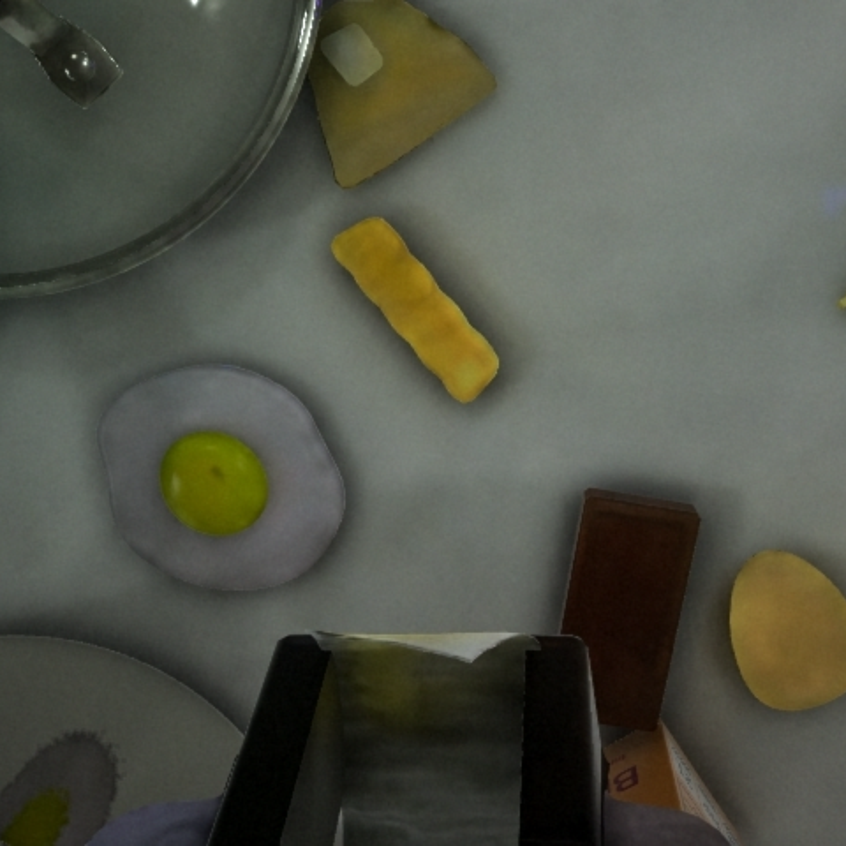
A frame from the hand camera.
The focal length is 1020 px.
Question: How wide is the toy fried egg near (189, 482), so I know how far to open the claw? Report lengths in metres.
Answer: Around 0.065 m across.

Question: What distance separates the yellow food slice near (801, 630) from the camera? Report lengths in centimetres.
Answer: 28.6 cm, roughly.

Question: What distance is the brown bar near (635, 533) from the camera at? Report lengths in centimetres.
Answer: Its depth is about 28.0 cm.

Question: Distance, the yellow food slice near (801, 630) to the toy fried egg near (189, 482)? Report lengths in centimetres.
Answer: Estimated: 17.6 cm.

